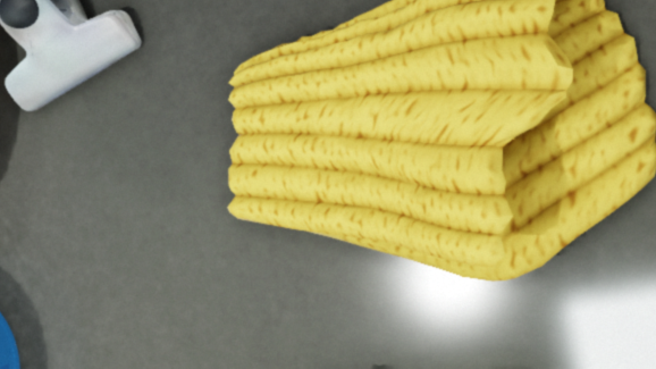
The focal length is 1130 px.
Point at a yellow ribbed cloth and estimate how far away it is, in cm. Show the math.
Position in the image: (455, 107)
Edge pixels: (261, 223), (636, 53)
Apparent size = √((636 - 261)² + (223 - 53)²) = 412 px
Real size ≈ 20.7 cm
Depth = focal length · real size / apparent size = 1130 · 20.7 / 412 = 56.8 cm
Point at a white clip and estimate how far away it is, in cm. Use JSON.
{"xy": [40, 30], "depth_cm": 63.7}
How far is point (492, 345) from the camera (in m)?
0.58
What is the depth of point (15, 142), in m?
0.68
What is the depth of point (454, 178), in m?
0.52
